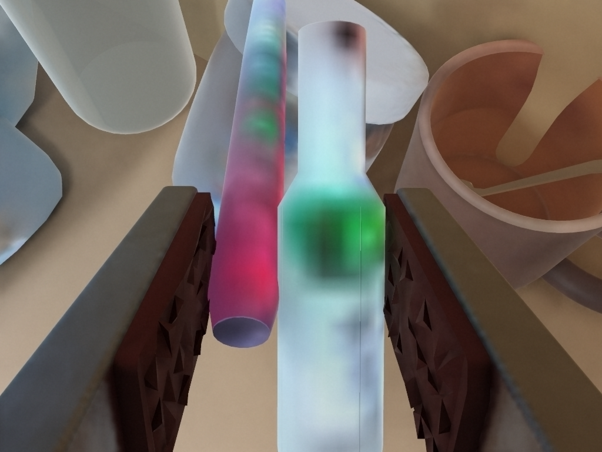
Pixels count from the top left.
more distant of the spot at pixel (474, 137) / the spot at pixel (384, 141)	spot at pixel (474, 137)
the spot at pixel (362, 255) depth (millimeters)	65
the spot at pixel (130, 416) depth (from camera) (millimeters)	41
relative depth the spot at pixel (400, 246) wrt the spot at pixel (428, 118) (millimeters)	-127
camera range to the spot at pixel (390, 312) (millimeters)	69
